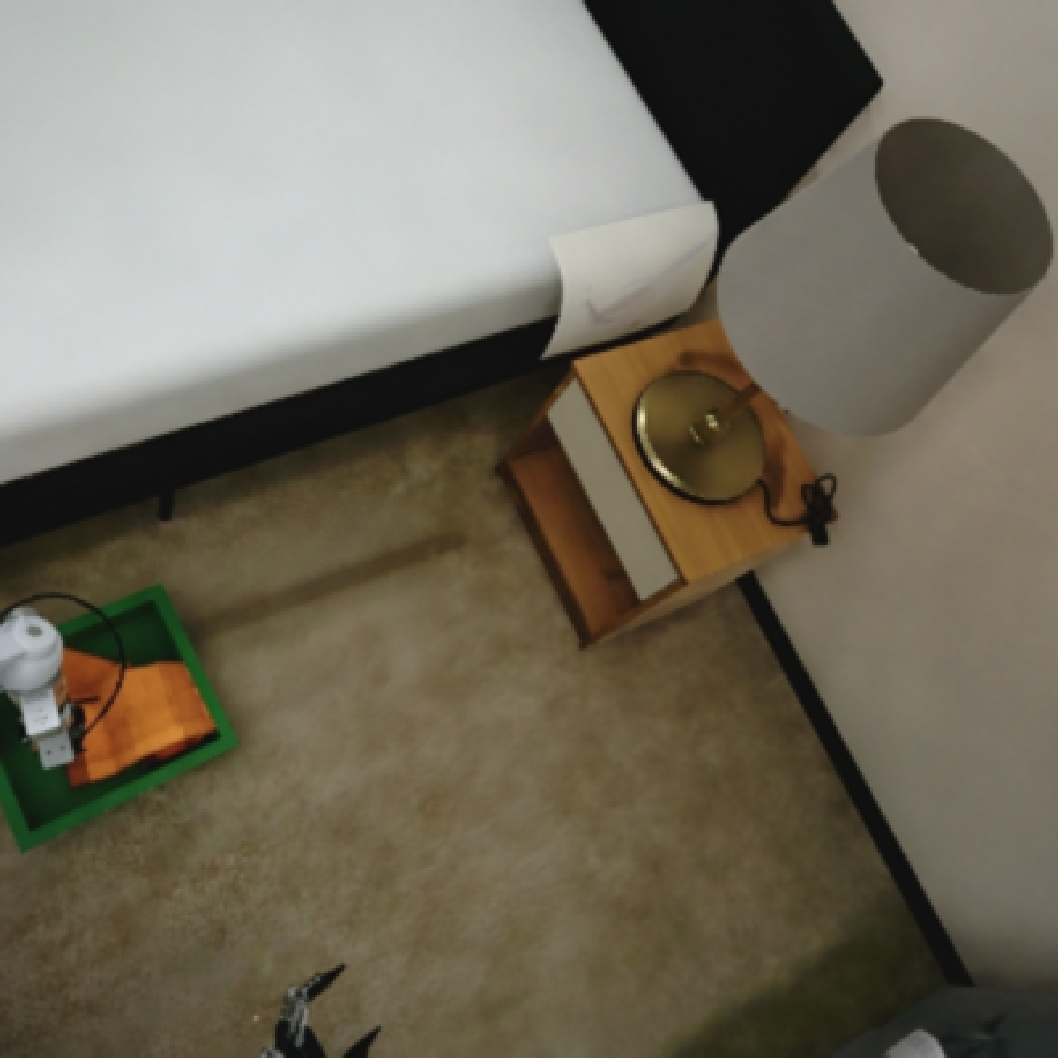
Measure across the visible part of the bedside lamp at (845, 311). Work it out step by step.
Actual size: about 63.3 cm
Edges: (690, 502), (986, 140)
Size in pixels = sqrt((986 - 690)^2 + (502 - 140)^2) = 468 px
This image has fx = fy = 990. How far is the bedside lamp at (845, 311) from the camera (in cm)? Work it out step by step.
Depth = focal length * actual size / size in pixels = 990 * 63.3 / 468 = 133.9 cm
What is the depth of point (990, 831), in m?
1.725
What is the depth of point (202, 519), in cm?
179.7
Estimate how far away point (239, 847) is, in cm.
162.0
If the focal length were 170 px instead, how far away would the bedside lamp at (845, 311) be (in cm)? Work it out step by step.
Depth = focal length * actual size / size in pixels = 170 * 63.3 / 468 = 23.0 cm
